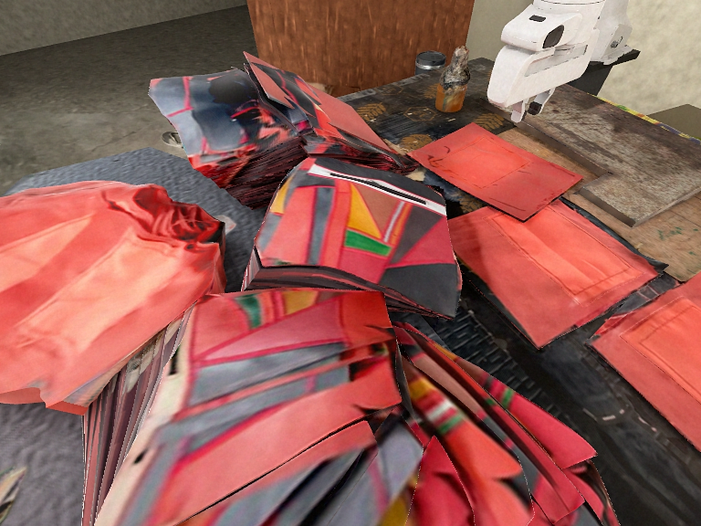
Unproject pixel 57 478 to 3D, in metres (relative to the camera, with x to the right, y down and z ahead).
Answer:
(-0.276, 0.203, 0.299)

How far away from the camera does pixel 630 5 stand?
163.2cm

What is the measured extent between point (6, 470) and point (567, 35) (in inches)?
32.13

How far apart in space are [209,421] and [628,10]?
2534 mm

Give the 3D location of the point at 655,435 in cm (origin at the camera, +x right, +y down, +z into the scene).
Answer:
(29.3, 16.5, 30.4)

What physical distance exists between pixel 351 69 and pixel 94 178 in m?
1.406

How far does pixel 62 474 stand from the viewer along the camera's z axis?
301 millimetres

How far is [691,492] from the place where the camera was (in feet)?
0.903

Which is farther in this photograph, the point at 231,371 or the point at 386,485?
the point at 231,371

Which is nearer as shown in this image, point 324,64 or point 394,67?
point 324,64

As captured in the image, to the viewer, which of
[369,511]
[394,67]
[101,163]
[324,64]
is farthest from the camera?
[394,67]

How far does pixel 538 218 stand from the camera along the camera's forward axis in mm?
490

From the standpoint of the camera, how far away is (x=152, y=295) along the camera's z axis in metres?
0.355

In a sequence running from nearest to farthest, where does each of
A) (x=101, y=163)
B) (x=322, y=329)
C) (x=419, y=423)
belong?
(x=419, y=423)
(x=322, y=329)
(x=101, y=163)

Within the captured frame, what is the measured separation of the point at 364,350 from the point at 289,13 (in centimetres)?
166.2

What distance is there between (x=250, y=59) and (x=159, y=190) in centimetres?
27.8

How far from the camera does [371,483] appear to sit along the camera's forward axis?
16.9 centimetres

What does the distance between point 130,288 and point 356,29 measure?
5.372ft

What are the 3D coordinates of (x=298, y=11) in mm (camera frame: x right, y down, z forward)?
(-231, -1108, 1397)

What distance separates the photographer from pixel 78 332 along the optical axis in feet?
1.085

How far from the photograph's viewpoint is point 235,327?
26.8 cm

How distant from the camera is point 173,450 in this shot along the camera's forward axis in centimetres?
18.5

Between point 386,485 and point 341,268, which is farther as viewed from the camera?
point 341,268
